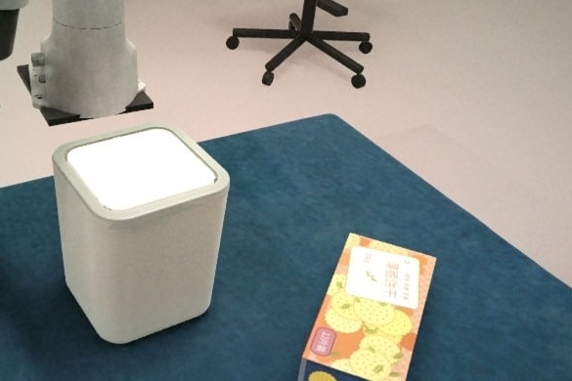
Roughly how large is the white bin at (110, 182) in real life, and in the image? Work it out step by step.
Real span ≈ 21.2 cm
Opposite edges: (135, 126), (158, 331)
Span in pixels = √((158 - 135)² + (331 - 126)²) = 206 px
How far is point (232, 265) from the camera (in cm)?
84.5
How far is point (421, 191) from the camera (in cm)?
99.8
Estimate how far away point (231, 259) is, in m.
0.854
